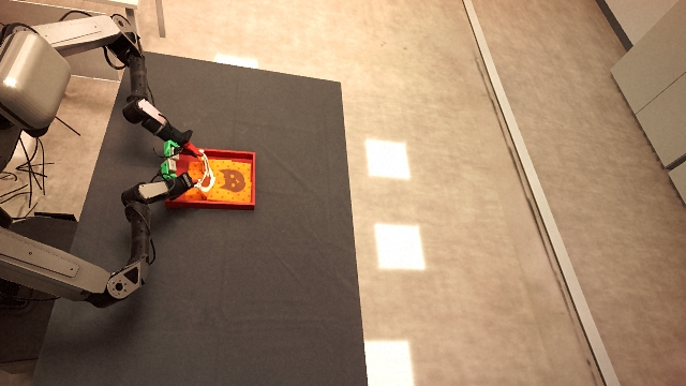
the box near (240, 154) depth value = 1.58 m
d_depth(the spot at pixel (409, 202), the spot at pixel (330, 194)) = 1.21 m
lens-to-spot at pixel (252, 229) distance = 1.46 m
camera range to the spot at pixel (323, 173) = 1.67 m
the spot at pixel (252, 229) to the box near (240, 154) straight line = 0.30 m
